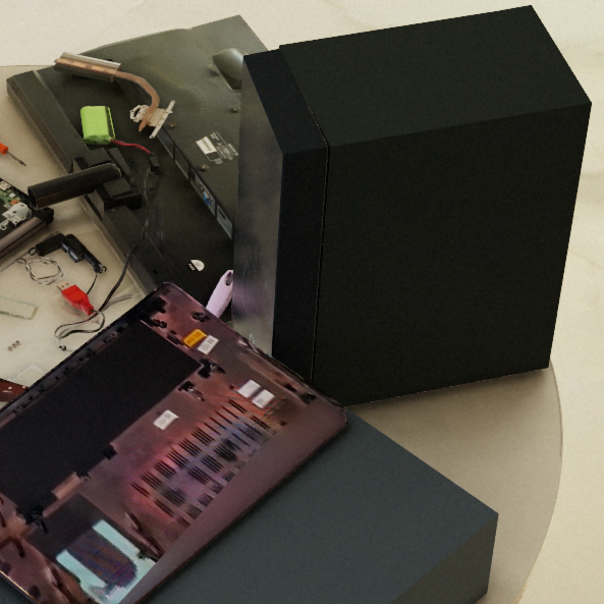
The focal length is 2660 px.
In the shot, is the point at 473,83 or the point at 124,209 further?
the point at 124,209

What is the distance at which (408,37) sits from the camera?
2.508m

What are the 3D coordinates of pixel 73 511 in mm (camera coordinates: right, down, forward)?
(-203, 186, 2357)

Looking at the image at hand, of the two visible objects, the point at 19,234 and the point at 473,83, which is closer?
the point at 473,83

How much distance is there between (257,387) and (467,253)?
241 mm

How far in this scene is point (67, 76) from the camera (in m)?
2.963

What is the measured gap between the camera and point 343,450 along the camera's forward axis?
244.7cm

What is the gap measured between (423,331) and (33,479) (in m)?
0.437

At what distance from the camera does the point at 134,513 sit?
236.4cm

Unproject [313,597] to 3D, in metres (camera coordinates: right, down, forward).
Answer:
(0.010, 0.258, 2.318)

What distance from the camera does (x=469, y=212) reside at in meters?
2.498

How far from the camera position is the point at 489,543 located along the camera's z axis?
2419 mm

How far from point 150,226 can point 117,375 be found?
34.8 centimetres

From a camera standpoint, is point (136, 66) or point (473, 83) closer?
point (473, 83)

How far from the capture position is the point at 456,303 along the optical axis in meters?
2.578

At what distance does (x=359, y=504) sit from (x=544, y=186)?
0.356 m

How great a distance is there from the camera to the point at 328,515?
2388 mm
